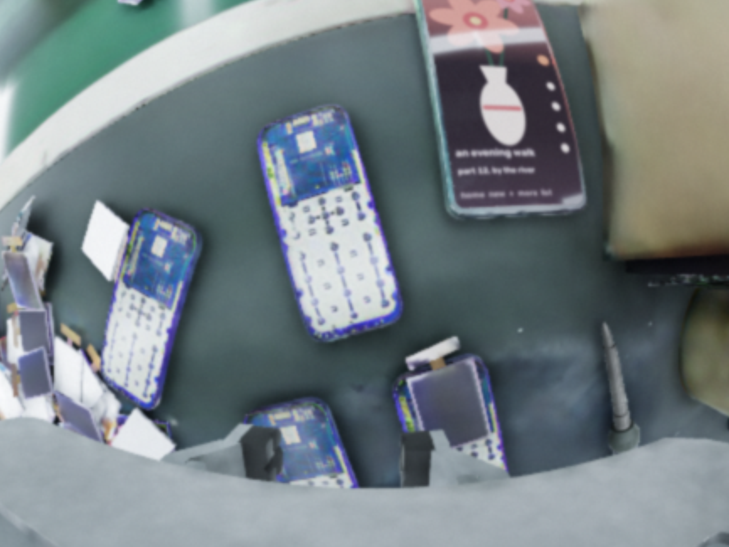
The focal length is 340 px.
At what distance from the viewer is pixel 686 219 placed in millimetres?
96

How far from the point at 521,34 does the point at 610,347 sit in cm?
18.7

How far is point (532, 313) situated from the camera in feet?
0.543

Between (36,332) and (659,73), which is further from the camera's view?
(36,332)

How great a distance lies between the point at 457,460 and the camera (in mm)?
83

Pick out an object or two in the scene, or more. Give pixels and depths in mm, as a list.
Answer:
- black pink rectangular slab (467, 39): 154 mm
- loose screen (39, 367): 161 mm
- phone circuit board (298, 172): 161 mm

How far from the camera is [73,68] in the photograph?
0.179 metres

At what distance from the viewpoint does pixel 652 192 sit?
118mm

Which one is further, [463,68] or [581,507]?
[463,68]

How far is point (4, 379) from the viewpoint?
156 millimetres

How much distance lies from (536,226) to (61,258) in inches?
12.14

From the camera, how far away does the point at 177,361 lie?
0.571ft

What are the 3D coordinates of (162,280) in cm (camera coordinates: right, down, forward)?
(-11.0, 0.4, 16.4)

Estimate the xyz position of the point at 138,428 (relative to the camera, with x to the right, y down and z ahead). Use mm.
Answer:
(-142, 97, 168)

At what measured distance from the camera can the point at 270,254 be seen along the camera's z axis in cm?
17.1

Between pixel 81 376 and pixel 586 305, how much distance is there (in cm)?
32.0

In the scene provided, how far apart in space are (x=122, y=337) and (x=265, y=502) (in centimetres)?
16.9

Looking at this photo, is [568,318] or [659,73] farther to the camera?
[568,318]
